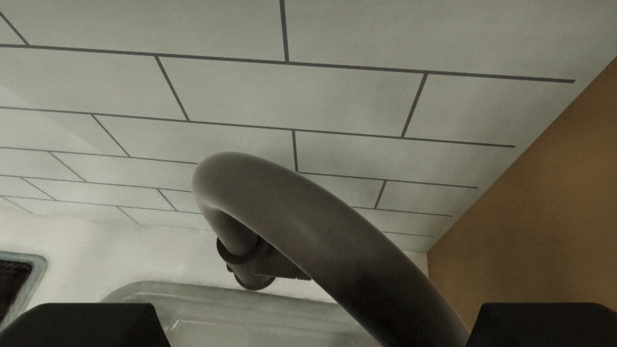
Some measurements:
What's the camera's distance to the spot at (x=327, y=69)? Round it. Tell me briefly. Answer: It's 11 centimetres away.
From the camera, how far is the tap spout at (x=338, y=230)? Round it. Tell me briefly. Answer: About 7 centimetres.
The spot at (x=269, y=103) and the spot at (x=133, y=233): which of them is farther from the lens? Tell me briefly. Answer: The spot at (x=133, y=233) is farther.
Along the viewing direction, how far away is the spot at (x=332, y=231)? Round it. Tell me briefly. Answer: Looks like 7 centimetres.
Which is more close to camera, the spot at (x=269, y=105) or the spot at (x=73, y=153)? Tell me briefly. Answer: The spot at (x=269, y=105) is closer to the camera.
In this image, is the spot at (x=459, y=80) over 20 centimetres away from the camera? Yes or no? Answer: no
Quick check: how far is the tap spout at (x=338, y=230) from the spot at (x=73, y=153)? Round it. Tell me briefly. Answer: About 19 centimetres.
